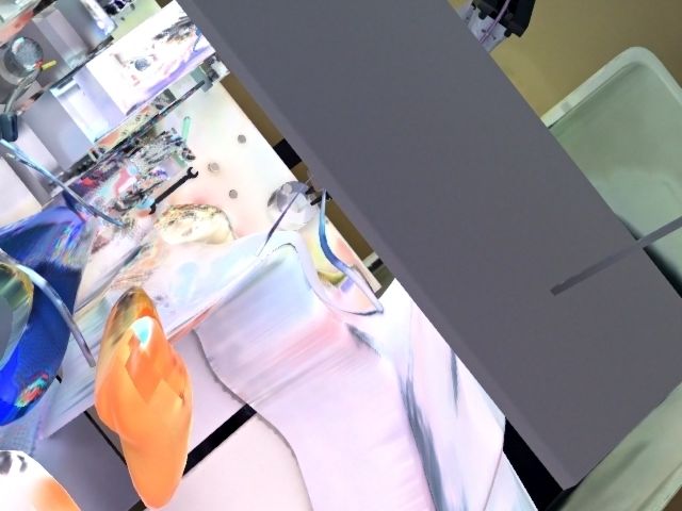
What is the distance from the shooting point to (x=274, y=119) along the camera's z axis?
2795 millimetres

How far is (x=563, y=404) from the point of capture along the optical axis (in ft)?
9.264

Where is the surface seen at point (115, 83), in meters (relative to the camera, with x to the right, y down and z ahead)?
(-0.356, -0.272, 4.160)

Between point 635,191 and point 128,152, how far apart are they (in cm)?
151.9

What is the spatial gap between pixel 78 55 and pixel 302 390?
0.659m

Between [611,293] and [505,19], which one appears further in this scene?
[505,19]

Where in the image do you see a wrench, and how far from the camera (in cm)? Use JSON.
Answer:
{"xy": [162, 195], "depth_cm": 446.3}

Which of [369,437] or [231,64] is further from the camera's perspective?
[369,437]

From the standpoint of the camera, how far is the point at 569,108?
16.929ft

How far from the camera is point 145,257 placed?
436.2 cm

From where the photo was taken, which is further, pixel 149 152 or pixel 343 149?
pixel 149 152

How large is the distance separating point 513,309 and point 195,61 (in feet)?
4.984

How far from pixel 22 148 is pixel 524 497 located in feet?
3.432

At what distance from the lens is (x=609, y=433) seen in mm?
2838

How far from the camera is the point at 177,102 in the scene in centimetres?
434.1

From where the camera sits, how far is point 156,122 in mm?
4329

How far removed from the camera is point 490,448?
4.365 meters

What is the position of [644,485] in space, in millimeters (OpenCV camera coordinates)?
(587, 446, 5096)
